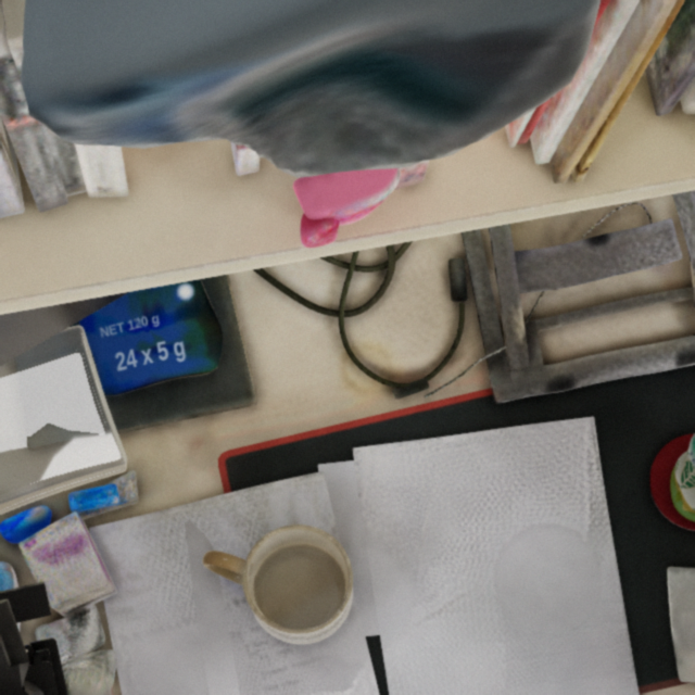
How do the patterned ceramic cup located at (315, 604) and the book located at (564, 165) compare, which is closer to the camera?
The book
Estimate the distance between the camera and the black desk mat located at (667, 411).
1.77 meters
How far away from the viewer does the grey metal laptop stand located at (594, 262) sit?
1.76 meters
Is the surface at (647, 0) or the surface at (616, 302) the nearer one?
The surface at (647, 0)
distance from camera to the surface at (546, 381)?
1.77 meters
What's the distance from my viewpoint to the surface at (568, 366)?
1.77 meters
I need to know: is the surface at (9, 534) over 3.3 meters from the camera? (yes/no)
No
